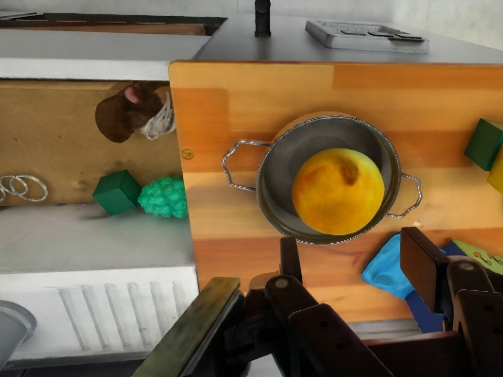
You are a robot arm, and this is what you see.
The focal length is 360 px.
Question: How far forward of the tool tip is the green block located at (x=115, y=191), along the tool axis? (Unit: centimeters)
Answer: 18.5

Question: From the jaws, how far left or right is the metal rings located at (x=13, y=191)? (Unit: centimeters)
Answer: 29.2 left

Question: How far forward is the toy grapes located at (x=174, y=195), measured from the fingertips along where the gripper points? (Unit: centimeters)
Answer: 18.3

